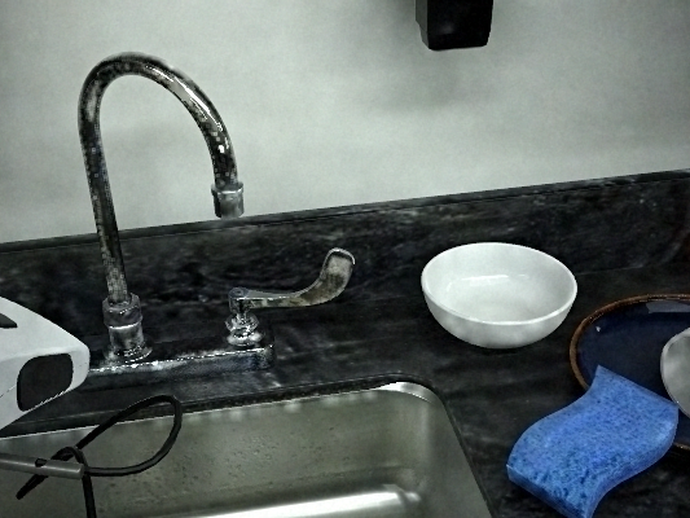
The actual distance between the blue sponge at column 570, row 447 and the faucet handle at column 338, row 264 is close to 24 centimeters.
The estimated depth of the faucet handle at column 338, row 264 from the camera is 74 centimeters.
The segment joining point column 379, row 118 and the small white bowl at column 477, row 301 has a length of 20 centimeters.
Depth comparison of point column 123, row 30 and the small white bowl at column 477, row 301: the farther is the small white bowl at column 477, row 301.
